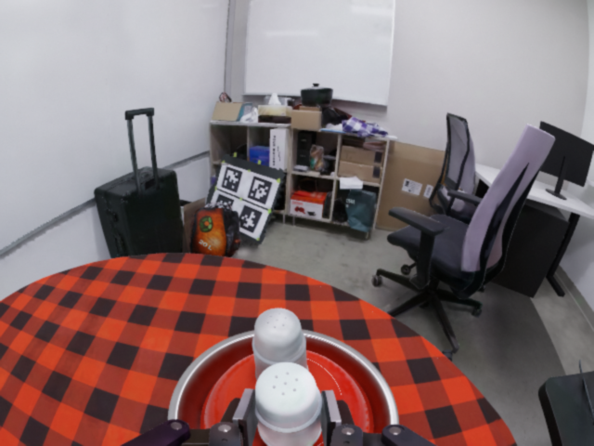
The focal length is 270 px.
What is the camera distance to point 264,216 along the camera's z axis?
6.350 ft

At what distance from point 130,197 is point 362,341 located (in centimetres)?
120.6

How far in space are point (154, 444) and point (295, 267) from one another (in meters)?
1.69

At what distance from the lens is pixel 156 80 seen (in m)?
1.37

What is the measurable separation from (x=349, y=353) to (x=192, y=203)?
5.300 ft

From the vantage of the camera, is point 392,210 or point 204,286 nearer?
point 204,286

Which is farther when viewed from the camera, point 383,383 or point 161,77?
point 161,77

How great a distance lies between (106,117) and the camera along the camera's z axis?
3.621ft

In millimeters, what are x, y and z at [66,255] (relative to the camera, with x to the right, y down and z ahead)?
(-1170, 167, 1021)

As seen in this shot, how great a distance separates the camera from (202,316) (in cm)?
37.1

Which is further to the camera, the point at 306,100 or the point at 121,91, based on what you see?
the point at 306,100

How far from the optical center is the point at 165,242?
1.44 m

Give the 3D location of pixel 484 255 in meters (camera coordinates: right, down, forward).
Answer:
(0.733, 0.129, 0.884)

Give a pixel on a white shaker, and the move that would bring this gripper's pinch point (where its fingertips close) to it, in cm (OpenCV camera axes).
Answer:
(291,383), offset (0.3, -2.9, -2.1)

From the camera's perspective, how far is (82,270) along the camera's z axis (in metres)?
0.42

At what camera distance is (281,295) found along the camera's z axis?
1.401ft

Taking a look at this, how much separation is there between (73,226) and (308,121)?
63.66 inches

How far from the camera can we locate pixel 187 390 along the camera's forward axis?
19.7cm
